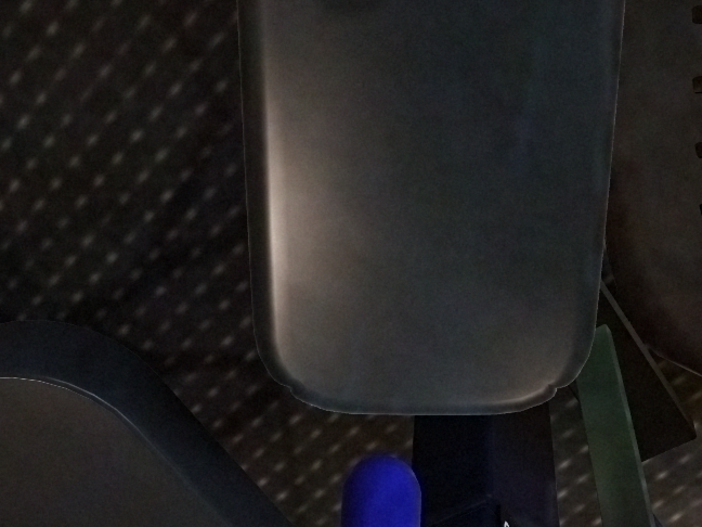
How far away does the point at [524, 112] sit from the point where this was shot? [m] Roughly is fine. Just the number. 0.17
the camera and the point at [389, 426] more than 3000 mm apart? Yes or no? No.
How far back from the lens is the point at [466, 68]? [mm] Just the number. 163
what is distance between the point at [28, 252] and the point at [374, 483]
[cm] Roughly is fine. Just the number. 66
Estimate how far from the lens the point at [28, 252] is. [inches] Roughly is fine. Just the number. 39
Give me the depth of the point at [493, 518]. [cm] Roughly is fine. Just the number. 55
